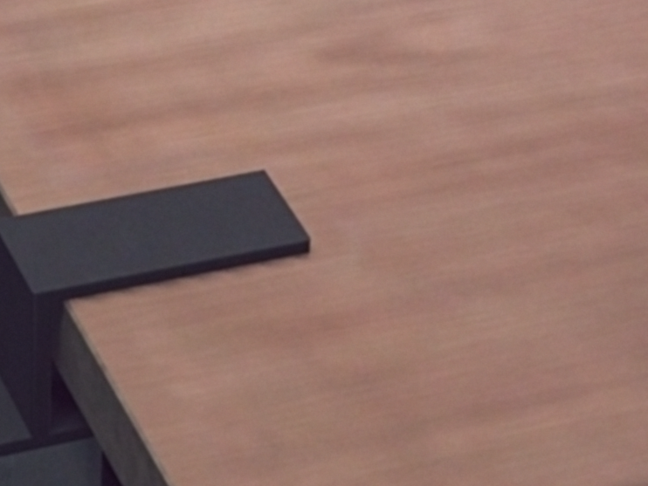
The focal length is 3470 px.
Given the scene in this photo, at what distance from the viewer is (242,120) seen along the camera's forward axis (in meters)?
0.589

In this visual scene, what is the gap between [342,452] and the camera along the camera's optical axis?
519mm

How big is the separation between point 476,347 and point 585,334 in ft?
0.059

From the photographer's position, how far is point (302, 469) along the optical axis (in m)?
0.515

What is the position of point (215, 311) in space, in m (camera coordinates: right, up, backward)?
(-0.017, -0.011, -0.545)

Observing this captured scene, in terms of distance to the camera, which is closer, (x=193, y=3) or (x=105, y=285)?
(x=105, y=285)

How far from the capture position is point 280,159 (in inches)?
22.86

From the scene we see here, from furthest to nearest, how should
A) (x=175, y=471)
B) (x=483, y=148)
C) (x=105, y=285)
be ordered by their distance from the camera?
(x=483, y=148), (x=105, y=285), (x=175, y=471)

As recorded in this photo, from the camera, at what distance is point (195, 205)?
56.3 cm

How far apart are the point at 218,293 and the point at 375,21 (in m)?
0.087

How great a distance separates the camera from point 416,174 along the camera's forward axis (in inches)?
22.81

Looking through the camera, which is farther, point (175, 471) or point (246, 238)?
point (246, 238)

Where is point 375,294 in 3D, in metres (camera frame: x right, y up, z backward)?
(0.008, -0.008, -0.552)

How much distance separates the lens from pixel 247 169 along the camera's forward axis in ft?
1.895

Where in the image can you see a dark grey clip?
[17, 373]

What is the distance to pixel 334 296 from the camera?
551mm
